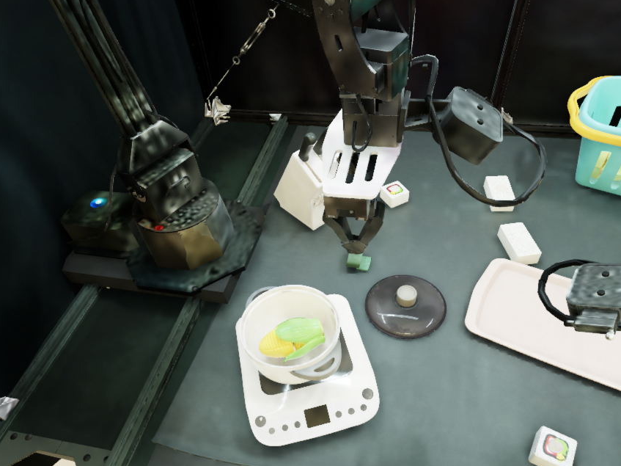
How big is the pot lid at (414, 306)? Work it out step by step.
Actual size ≈ 11.4 cm
Opposite edges: (365, 306), (446, 306)
Apparent size = 446 - 365 = 81 px
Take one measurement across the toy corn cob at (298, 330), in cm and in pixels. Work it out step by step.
Actual size ≈ 5.7 cm
Opposite edges: (275, 332), (321, 330)
Apparent size = √((321 - 275)² + (332 - 330)²) = 46 px
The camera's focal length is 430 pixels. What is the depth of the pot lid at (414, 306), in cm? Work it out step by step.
Depth = focal length × actual size / apparent size = 430 × 11.4 / 81 = 60.5 cm
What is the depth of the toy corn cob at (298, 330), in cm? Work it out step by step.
Depth = focal length × actual size / apparent size = 430 × 5.7 / 46 = 53.3 cm
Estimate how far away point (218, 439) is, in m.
0.51
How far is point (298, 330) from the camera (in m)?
0.51
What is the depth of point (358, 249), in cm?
43.5
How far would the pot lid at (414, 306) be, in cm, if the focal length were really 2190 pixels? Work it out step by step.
Depth = focal length × actual size / apparent size = 2190 × 11.4 / 81 = 308.2 cm
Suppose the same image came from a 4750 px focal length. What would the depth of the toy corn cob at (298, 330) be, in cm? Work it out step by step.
Depth = focal length × actual size / apparent size = 4750 × 5.7 / 46 = 588.6 cm
